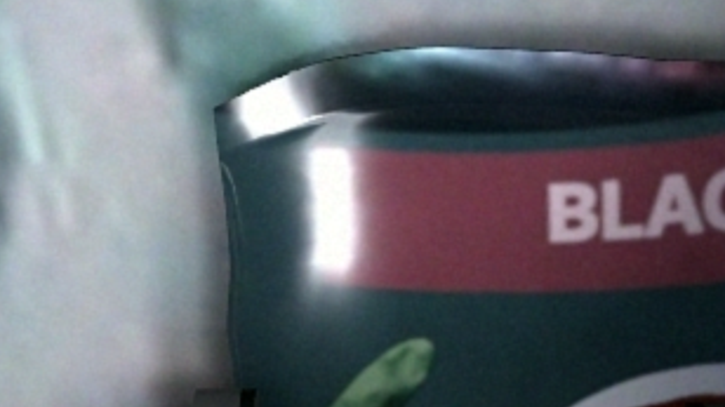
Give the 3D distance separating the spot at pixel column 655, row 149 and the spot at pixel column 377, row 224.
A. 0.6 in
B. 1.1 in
B
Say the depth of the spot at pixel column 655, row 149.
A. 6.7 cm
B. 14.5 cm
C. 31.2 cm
B
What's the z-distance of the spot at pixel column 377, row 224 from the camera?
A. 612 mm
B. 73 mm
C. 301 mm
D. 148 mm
D
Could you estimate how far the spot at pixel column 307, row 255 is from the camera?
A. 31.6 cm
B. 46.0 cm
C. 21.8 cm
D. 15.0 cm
D
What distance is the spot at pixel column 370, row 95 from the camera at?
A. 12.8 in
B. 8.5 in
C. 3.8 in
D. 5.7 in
D
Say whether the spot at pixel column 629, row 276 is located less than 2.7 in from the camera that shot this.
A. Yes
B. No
B
